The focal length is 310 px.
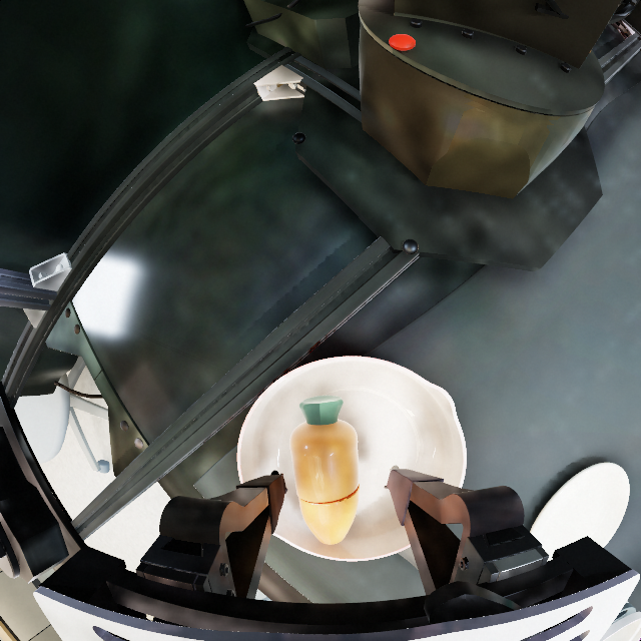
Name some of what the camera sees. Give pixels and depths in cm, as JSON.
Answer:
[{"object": "toy carrot", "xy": [325, 504], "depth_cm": 13.3}]

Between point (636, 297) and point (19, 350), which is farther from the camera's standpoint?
point (19, 350)

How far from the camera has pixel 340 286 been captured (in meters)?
0.157

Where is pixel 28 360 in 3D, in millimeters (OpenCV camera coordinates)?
(-287, 39, 210)

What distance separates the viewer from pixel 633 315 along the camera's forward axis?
5.66 inches

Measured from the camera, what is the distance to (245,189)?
190mm

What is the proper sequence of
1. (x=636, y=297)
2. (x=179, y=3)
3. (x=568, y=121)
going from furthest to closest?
(x=636, y=297), (x=179, y=3), (x=568, y=121)

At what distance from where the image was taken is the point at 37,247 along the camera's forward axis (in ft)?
0.573

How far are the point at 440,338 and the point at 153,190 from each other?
220mm

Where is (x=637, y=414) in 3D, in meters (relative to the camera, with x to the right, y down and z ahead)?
(0.236, 0.070, 0.138)

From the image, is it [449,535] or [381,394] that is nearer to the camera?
[449,535]

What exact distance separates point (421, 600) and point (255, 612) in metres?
0.038

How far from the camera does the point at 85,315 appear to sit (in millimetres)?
206

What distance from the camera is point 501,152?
0.351ft

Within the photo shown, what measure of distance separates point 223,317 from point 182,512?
0.129 m

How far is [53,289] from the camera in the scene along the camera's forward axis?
18.5 centimetres

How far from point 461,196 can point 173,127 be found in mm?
219

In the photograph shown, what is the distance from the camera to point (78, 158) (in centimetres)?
14.8
